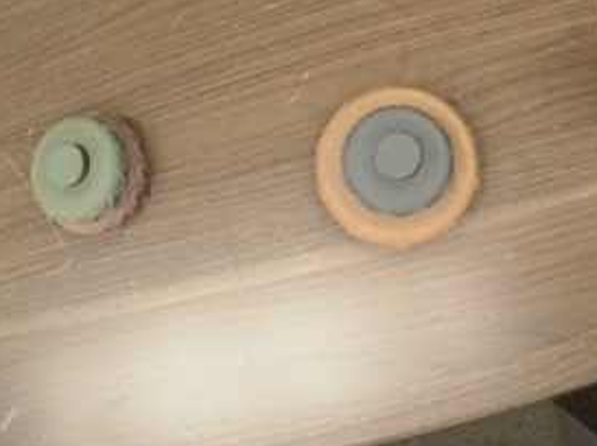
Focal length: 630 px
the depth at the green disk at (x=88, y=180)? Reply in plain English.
I'd estimate 356 mm.
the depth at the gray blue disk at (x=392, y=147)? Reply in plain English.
I'd estimate 319 mm.
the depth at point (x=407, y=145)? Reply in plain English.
I'd estimate 318 mm.
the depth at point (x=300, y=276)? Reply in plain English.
I'd estimate 367 mm.
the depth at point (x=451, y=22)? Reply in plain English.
I'd estimate 365 mm.
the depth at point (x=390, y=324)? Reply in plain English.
I'd estimate 356 mm.
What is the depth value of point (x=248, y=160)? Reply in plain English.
It's 378 mm away.
